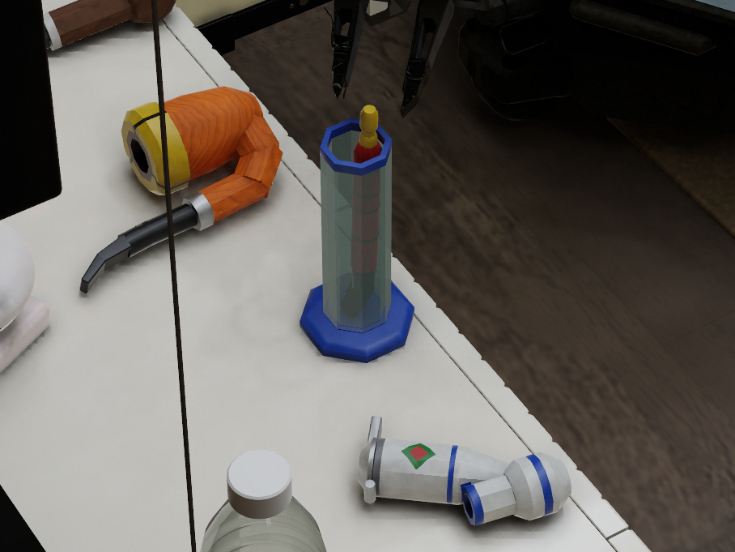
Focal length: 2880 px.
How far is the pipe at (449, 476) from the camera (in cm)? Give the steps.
Real size ≈ 11.7 cm
Opposite edges: (359, 456), (564, 502)
Apparent size = √((564 - 359)² + (502 - 456)²) = 210 px
Depth = focal length · real size / apparent size = 2880 · 11.7 / 210 = 160.5 cm
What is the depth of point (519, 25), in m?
2.290
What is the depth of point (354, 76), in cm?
251.1
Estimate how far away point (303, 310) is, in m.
1.727
